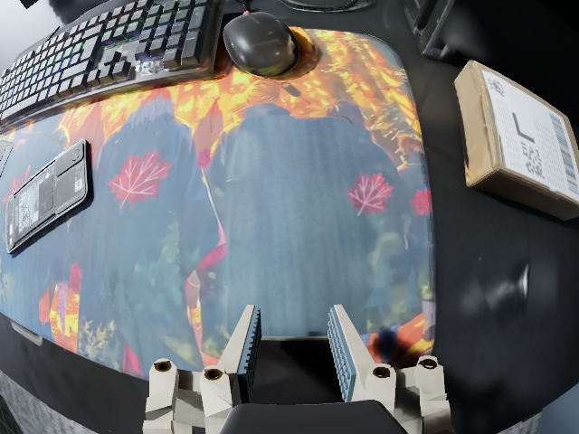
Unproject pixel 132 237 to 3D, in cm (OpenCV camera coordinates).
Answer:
(-12.2, 1.6, 17.6)

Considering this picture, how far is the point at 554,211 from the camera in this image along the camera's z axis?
16.9 centimetres

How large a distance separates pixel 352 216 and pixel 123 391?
23.2cm

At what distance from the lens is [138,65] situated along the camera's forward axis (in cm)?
19.5

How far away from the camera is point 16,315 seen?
15.4 cm

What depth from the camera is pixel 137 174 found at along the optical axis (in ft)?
0.620

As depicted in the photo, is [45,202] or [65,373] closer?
[65,373]

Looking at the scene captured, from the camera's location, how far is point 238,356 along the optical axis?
0.089 meters

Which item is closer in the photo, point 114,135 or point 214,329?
point 214,329

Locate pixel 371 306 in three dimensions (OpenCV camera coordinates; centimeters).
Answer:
(5.6, 6.1, 16.3)

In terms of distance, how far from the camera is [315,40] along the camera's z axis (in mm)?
225

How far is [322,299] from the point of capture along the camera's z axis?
0.542ft

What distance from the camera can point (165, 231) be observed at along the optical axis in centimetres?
17.7

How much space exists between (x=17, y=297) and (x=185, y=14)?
35.0 cm

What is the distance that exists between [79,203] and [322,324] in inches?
8.89

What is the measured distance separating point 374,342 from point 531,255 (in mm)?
184
